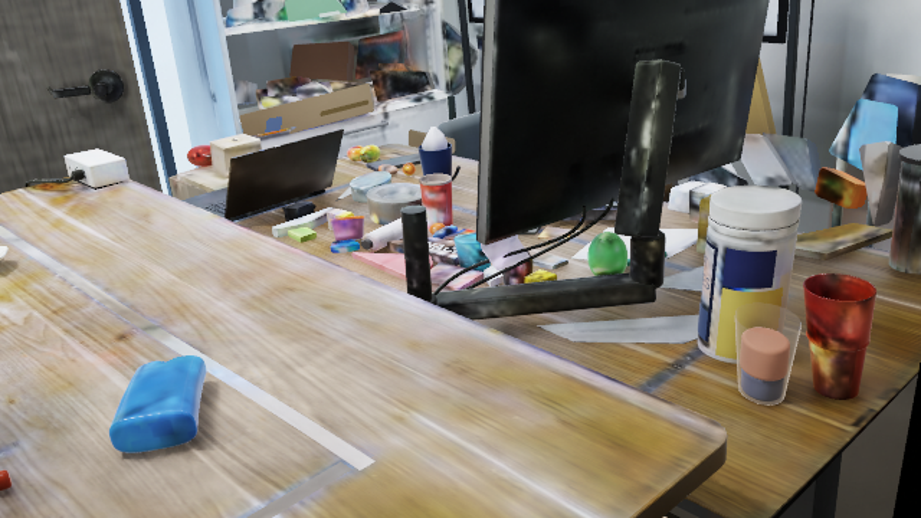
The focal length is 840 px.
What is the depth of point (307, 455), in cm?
75.5
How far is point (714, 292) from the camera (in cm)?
105.6
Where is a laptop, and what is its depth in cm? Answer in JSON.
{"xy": [255, 184], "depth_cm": 169.8}
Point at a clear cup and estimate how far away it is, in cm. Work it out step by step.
Pixel: (756, 347)
Edges: (768, 303), (768, 405)
Apparent size = 405 − 303 = 102 px
Physical size ≈ 12.2 cm
Depth = focal length × physical size ÷ apparent size = 840 × 12.2 ÷ 102 = 100.5 cm
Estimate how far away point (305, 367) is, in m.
0.905
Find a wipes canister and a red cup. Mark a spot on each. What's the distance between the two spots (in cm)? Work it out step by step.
Wipes canister: pixel (750, 219), depth ≈ 99.3 cm
Red cup: pixel (854, 307), depth ≈ 92.4 cm
Gap across the image ≈ 13.5 cm
Depth gap = 99.3 − 92.4 = 6.9 cm
Distance = √(gap across the image² + depth gap²) = √(13.5² + 6.9²) = 15.2 cm
